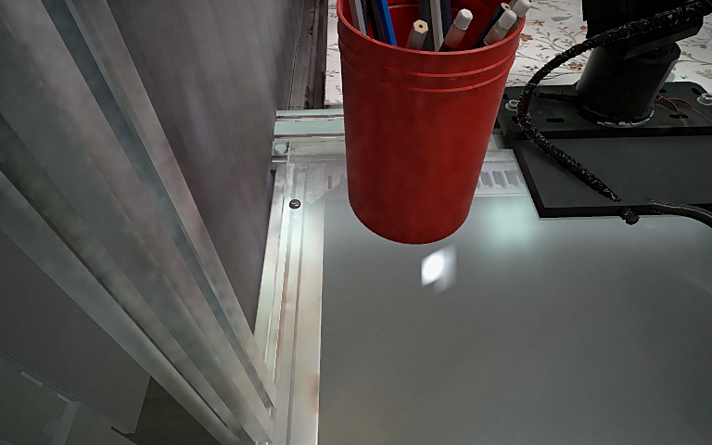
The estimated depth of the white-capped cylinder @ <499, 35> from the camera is 20.4 centimeters.
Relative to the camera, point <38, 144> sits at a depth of 7.5 centimeters.
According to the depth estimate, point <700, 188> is 33.9 centimeters from the camera.
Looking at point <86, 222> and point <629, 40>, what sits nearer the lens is point <86, 222>.
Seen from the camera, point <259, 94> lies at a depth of 35.9 centimeters.
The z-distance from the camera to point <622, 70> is 34.2 centimeters.
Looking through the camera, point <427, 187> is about 27.1 centimeters away.
